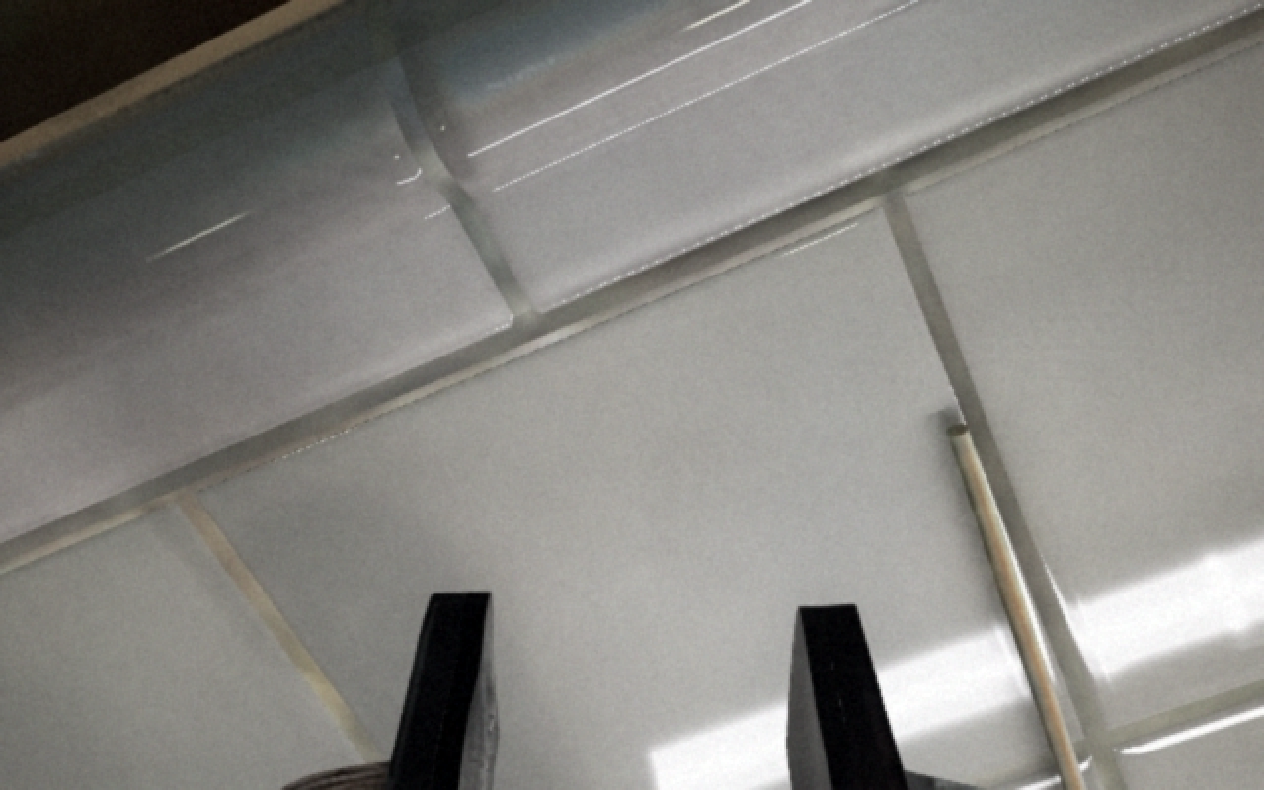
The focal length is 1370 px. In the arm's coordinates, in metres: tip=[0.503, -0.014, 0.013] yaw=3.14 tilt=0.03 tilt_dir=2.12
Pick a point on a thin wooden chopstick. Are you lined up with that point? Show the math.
Thin wooden chopstick: pixel (966, 467)
Where the gripper would land: (638, 474)
Gap right in the picture ~ 0.046 m
Gap up in the picture ~ 0.003 m
Picture right, in the arm's axes = (cos(yaw), sin(yaw)) = (cos(3.14), sin(3.14)) = (-1.000, 0.002)
Picture up, in the arm's axes = (-sin(yaw), cos(yaw)) = (-0.002, -1.000)
Move = gap right * picture right + gap up * picture up = 0.046 * (-1.000, 0.002) + 0.003 * (-0.002, -1.000) = (-0.046, -0.003) m
New position = tip + move = (0.503, -0.014) + (-0.046, -0.003) = (0.457, -0.017) m
Distance to move = sqrt((-0.046)**2 + (-0.003)**2) = 0.046 m
Lined up (within 0.02 m)? 0.046 >= 0.02, so no
